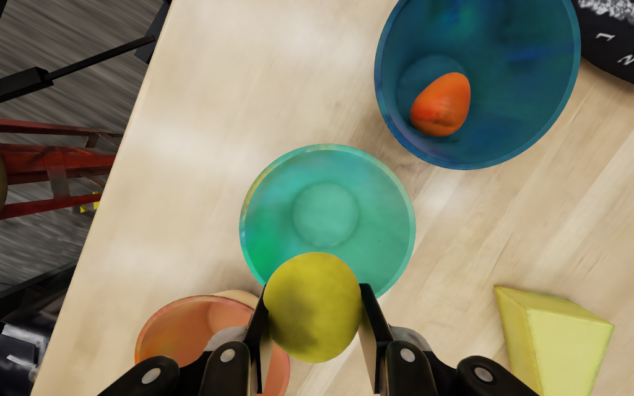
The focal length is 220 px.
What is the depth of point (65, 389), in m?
0.248
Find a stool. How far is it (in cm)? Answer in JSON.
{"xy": [32, 160], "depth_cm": 63.5}
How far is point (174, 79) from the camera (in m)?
0.191
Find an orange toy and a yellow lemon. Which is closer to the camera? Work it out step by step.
Orange toy: pixel (431, 104), depth ≈ 15.0 cm
Yellow lemon: pixel (329, 315), depth ≈ 8.4 cm
Depths: 8.4 < 15.0
Closer: yellow lemon
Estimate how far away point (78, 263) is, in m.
0.222
